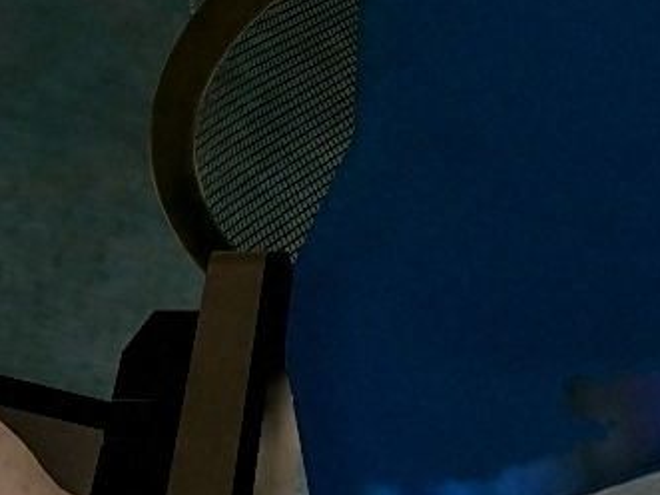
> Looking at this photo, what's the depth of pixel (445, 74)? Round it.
around 16 centimetres
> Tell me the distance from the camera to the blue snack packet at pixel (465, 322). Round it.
around 14 centimetres
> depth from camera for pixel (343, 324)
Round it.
around 14 centimetres
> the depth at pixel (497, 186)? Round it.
around 15 centimetres
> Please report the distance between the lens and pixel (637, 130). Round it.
around 15 centimetres
